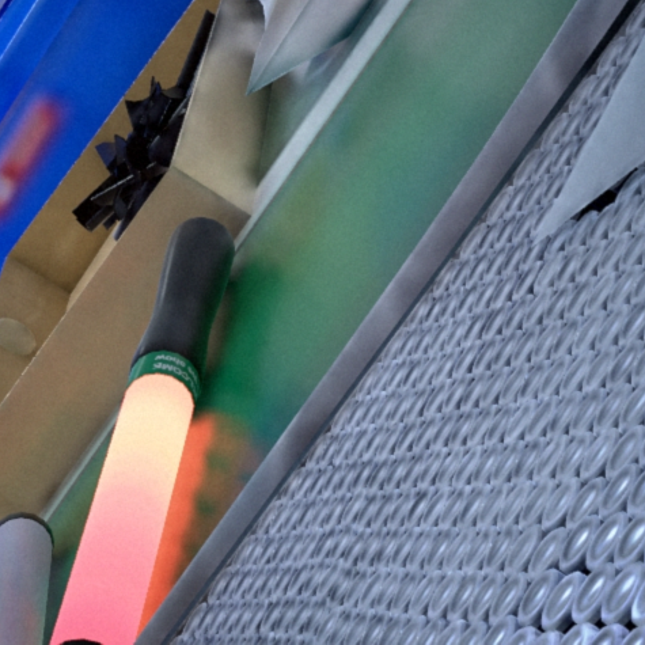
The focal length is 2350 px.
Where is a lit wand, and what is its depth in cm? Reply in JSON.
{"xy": [131, 524], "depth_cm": 83.1}
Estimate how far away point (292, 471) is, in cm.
56.2
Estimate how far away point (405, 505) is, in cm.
44.5
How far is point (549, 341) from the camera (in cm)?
42.3
